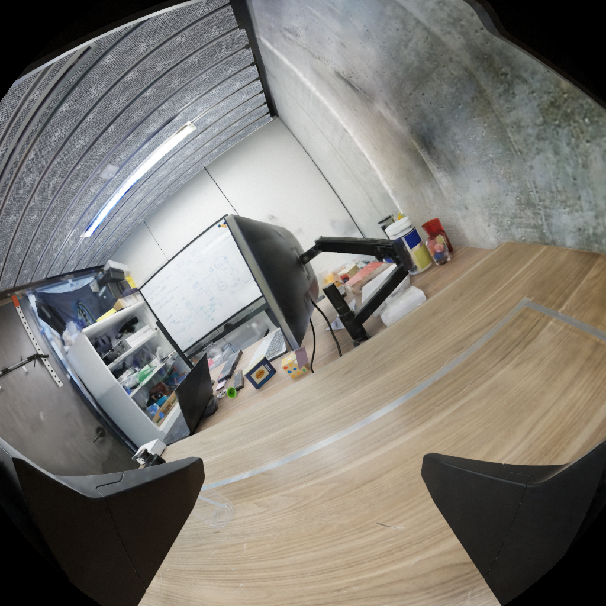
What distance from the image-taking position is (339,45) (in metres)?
0.553

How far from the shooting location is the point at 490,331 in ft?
1.167

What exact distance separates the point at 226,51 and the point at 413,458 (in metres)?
1.908

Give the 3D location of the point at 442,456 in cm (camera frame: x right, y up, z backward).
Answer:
(5.1, -5.6, -6.9)

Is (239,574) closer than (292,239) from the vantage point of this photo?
Yes

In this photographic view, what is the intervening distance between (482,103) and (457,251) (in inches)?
22.66

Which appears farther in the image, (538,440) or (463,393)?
(463,393)

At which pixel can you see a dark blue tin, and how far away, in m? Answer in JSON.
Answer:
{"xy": [254, 373], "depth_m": 0.849}

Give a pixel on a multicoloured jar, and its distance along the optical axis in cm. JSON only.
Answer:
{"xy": [441, 250], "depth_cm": 77.3}

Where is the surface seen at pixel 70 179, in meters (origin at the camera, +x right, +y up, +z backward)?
(-1.494, 0.794, -0.972)

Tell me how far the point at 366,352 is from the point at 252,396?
1.500 ft

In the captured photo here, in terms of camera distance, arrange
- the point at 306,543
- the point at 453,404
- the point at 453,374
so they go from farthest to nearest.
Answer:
the point at 453,374 → the point at 453,404 → the point at 306,543

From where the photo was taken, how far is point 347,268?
5.461 feet

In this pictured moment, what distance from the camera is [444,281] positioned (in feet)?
2.272

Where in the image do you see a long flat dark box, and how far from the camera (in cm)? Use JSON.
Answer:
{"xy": [225, 372], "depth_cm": 118.8}

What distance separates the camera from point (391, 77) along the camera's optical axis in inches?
20.46

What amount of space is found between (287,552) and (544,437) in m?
0.346

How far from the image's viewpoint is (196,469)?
71 mm

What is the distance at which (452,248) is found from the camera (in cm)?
83.9

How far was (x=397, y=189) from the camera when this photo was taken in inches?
41.91
